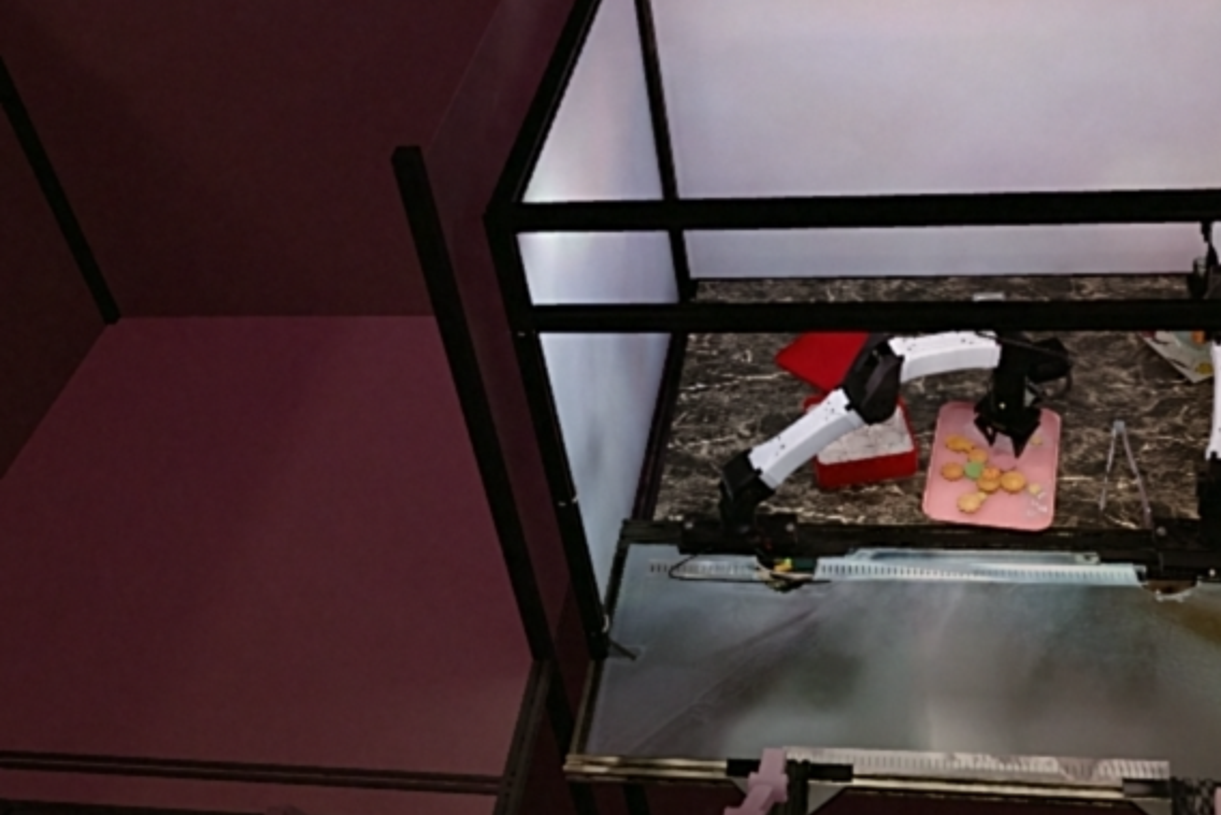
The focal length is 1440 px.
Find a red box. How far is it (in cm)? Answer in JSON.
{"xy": [884, 472], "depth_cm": 258.3}
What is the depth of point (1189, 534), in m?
2.375
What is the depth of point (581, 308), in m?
1.909
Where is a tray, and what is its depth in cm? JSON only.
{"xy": [1028, 465], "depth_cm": 257.7}
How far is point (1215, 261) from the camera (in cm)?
256.9
